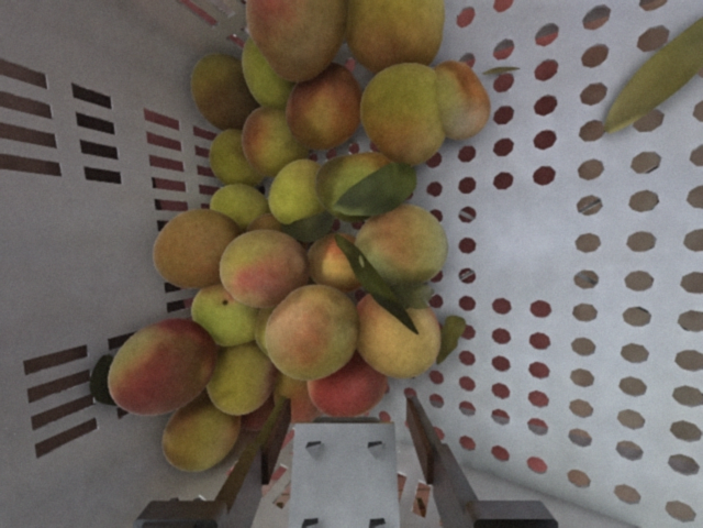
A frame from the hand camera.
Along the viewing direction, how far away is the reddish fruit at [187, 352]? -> Somewhere near 6.6 in.
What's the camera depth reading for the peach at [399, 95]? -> Its depth is about 5.7 in.
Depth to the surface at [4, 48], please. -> 5.6 in.
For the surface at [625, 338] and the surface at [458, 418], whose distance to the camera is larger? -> The farther one is the surface at [458, 418].
